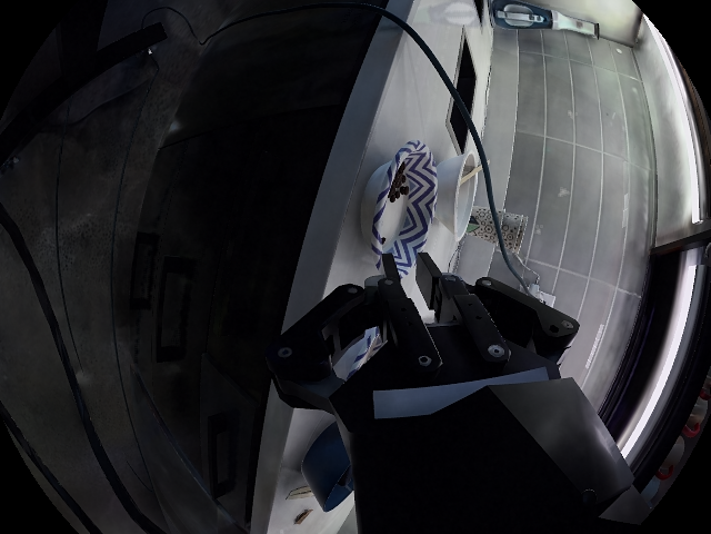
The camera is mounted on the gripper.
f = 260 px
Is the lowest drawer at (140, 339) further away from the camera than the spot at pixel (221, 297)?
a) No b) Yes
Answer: b) Yes
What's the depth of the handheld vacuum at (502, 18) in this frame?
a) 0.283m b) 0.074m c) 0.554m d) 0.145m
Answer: c) 0.554m
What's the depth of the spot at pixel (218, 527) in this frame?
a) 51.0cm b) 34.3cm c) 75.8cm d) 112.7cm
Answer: b) 34.3cm
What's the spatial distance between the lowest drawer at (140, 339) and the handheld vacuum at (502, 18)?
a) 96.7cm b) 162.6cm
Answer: b) 162.6cm
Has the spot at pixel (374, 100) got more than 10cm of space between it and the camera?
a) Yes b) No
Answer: a) Yes
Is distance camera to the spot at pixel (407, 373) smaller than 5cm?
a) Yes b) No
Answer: b) No
